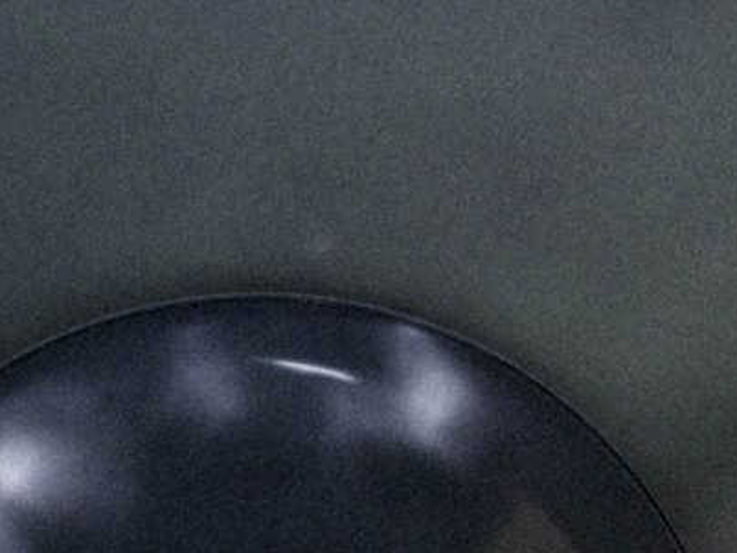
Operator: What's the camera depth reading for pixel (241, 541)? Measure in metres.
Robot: Approximately 0.167 m
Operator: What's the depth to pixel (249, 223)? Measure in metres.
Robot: Approximately 0.179 m
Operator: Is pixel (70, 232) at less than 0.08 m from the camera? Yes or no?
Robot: No
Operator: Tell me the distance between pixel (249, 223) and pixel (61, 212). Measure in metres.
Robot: Approximately 0.023 m
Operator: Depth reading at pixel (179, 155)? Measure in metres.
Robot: Approximately 0.178 m
